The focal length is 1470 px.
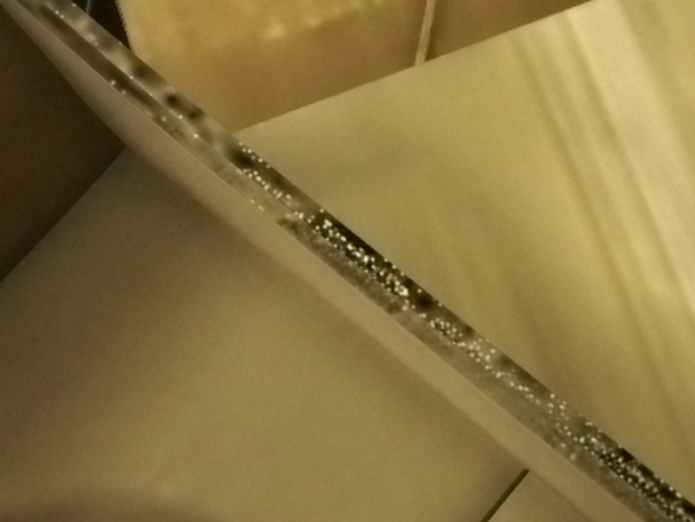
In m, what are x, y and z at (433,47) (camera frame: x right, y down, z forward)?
(0.024, -0.060, 0.409)

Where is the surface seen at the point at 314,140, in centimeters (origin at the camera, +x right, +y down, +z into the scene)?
(-0.7, -2.6, 31.3)

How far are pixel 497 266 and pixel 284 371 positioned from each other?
0.160 ft

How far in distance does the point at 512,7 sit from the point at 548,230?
126mm

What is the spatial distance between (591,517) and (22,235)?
4.99 inches

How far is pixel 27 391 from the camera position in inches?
11.79

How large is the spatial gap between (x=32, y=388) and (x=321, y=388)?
0.192ft

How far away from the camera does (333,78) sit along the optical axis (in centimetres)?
41.1

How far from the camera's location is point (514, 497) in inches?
10.78

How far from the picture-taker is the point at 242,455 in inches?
11.34

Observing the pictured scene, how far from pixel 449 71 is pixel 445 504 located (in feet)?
0.303

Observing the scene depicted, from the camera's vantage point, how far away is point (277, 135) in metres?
0.314

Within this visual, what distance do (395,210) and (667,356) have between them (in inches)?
2.50

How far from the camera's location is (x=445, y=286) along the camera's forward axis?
0.989 ft

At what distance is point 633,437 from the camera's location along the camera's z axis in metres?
0.289

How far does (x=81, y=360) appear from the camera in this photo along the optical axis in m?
0.299

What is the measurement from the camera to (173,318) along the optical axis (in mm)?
298

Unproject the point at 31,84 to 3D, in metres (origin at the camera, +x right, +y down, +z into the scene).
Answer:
(-0.056, -0.031, 0.262)
